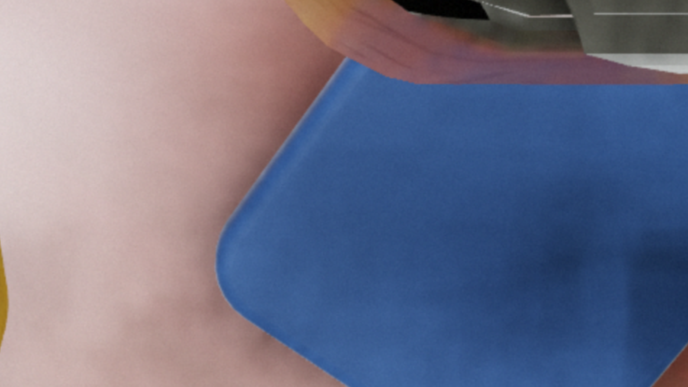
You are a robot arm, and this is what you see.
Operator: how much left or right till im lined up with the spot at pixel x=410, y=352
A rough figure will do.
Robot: Right: 1 centimetre.
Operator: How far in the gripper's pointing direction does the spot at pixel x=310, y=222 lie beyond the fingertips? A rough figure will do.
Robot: Around 3 centimetres.
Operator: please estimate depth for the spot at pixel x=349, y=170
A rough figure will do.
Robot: Around 15 centimetres.
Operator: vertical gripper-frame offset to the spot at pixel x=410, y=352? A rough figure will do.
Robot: Down: 3 centimetres.
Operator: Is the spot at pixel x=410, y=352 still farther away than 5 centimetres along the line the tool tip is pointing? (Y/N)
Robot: N.
